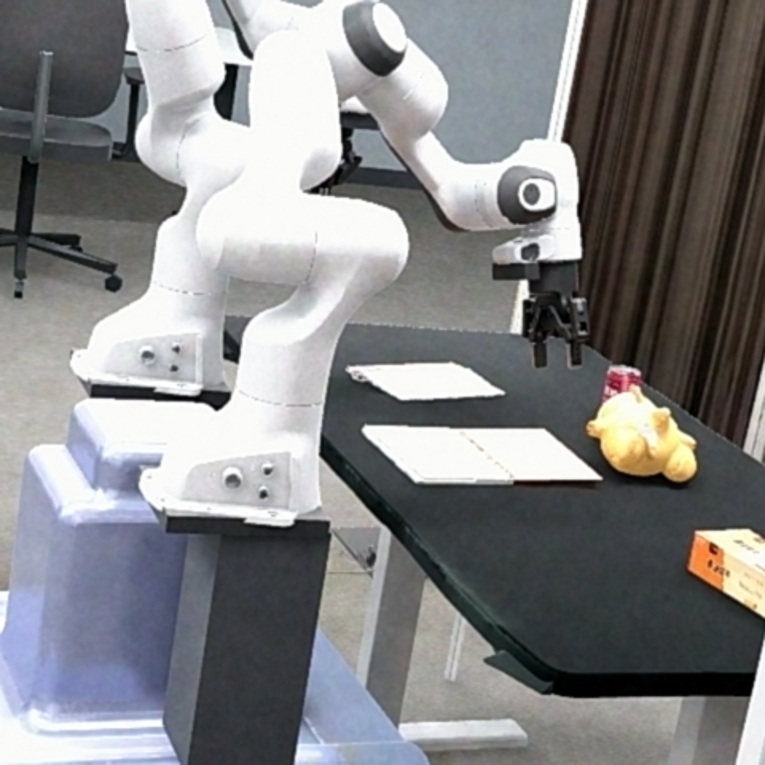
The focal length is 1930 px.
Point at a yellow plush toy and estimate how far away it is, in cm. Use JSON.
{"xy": [649, 440], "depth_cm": 274.2}
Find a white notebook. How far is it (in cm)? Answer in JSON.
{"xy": [469, 392], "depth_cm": 307.8}
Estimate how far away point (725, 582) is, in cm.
241.8
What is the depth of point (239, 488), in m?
2.33
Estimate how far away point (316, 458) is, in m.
2.39
